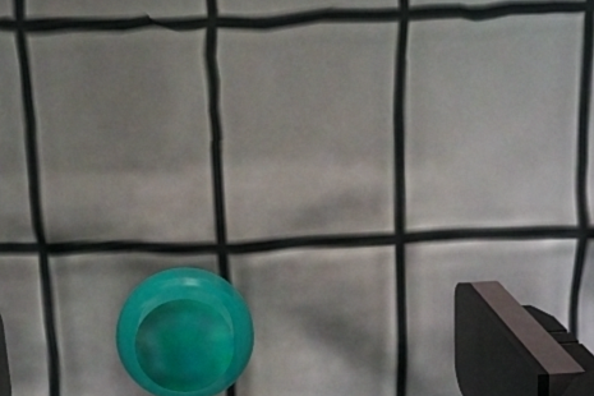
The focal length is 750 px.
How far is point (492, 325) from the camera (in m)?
0.12
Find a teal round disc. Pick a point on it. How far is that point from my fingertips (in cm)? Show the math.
Where the fingertips would meet: pixel (230, 329), depth ≈ 14.9 cm
Teal round disc: pixel (170, 322), depth ≈ 15.3 cm
Forward = object depth - fingertip depth = 15.3 - 14.9 = 0.4 cm
Right of the fingertips ≈ -1.2 cm
Down from the fingertips ≈ 0.0 cm
Total distance = √(forward² + right² + down²) = √(0.4² + (-1.2)² + 0.0²) = 1.3 cm
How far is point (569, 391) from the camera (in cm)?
9.8
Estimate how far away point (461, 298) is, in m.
0.14
